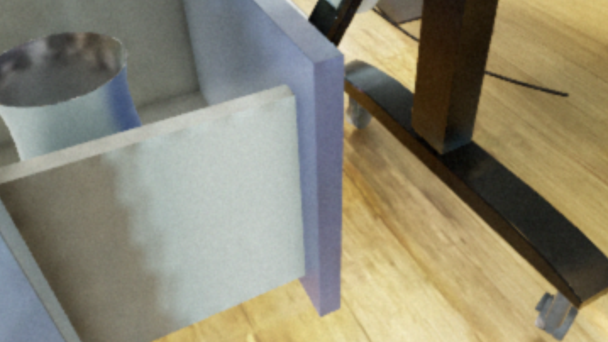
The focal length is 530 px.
camera to the point at (55, 22) longer than camera to the point at (156, 332)?
A) No
B) Yes
Answer: B) Yes
camera to the point at (425, 258) longer than camera to the point at (358, 27)?
A) No
B) Yes
Answer: A) No
camera to the point at (320, 5) longer than camera to the point at (466, 141)?
A) Yes
B) No
Answer: B) No
Where along the depth axis is the point at (38, 242), counting from the camera?
A) 27.6 cm
B) 53.2 cm
Answer: A) 27.6 cm
how far away is the point at (466, 141) from the point at (156, 332)
A) 56.5 cm
B) 112.4 cm
Answer: A) 56.5 cm
What distance separates the point at (358, 27) from the point at (55, 22)?
A) 107.0 cm
B) 53.9 cm
Answer: A) 107.0 cm
